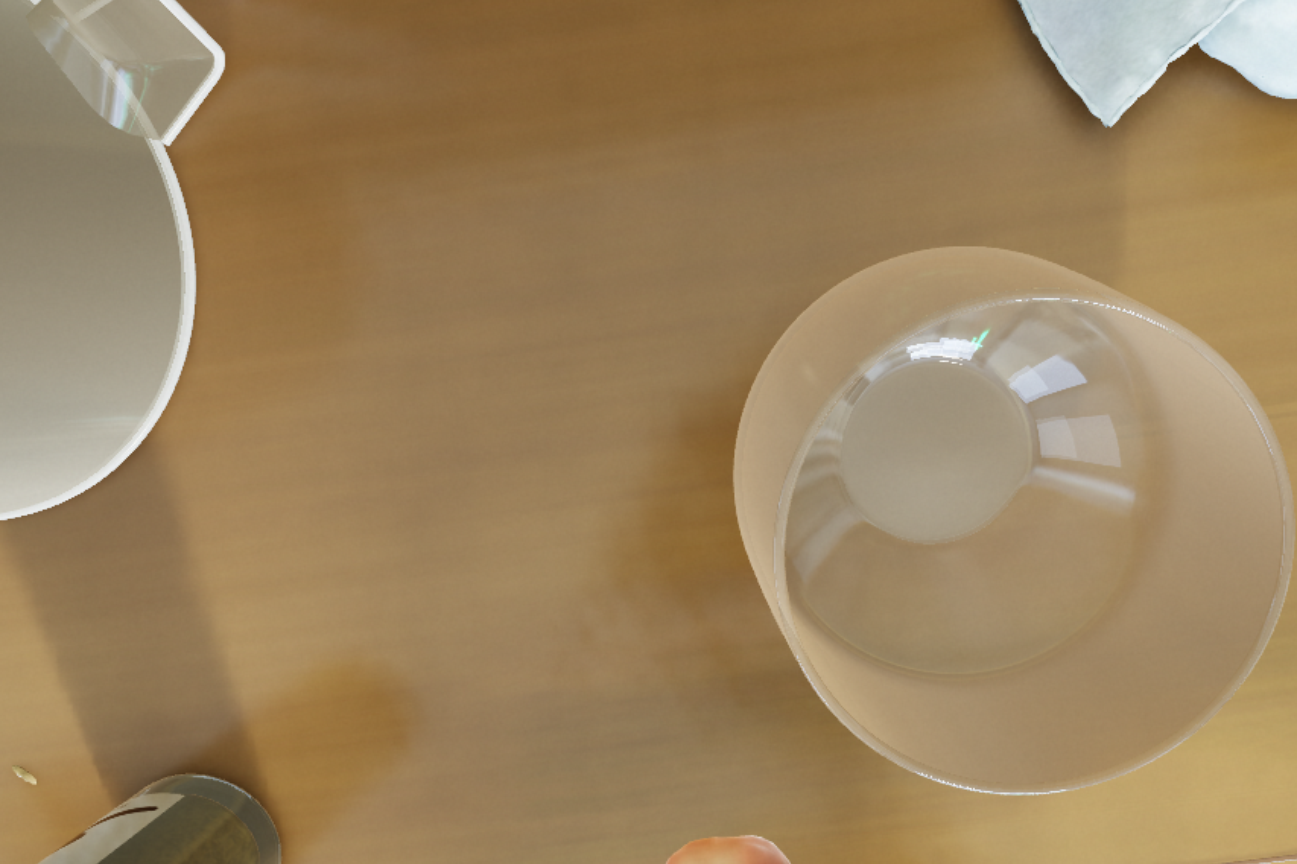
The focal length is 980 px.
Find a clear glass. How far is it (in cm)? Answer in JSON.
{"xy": [914, 431], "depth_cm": 23.2}
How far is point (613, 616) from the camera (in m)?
0.25
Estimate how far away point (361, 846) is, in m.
0.27
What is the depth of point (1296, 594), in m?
0.25
